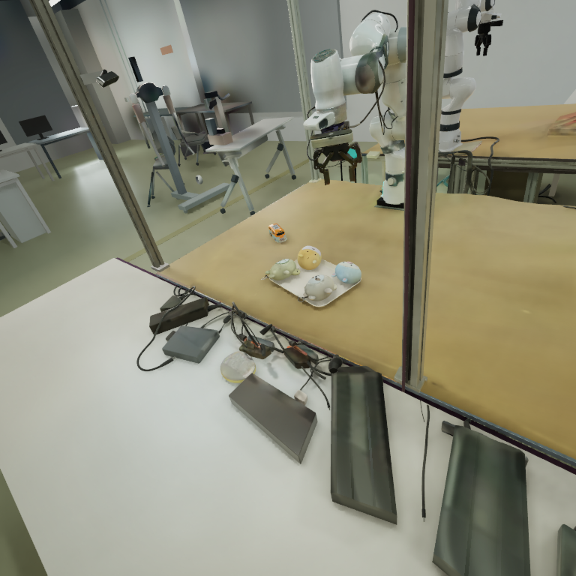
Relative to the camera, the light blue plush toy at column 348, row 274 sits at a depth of 3.9 ft.
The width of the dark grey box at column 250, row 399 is 0.3 ft.
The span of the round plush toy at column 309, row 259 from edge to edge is 0.3 ft.
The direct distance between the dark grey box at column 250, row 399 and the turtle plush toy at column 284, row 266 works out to 1.8 ft.
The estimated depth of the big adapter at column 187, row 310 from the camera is 4.1 ft.
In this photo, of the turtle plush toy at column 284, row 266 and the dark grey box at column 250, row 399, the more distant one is the turtle plush toy.
